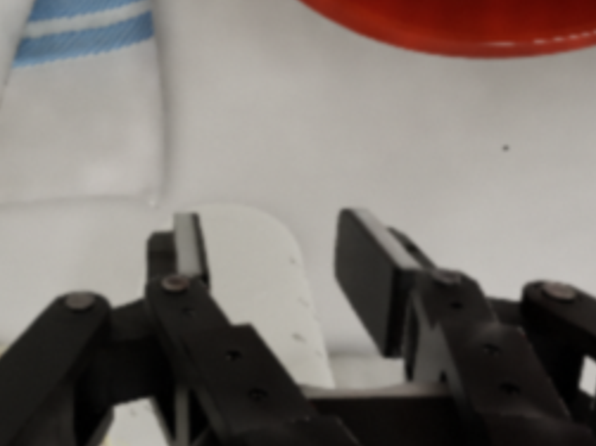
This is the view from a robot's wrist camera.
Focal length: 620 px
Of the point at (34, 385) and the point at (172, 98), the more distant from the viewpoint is the point at (172, 98).
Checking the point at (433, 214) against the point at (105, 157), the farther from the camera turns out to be the point at (433, 214).
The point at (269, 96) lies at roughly 231 mm from the camera.
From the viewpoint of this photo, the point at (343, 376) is 326 mm away.
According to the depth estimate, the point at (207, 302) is 117 mm from the camera.
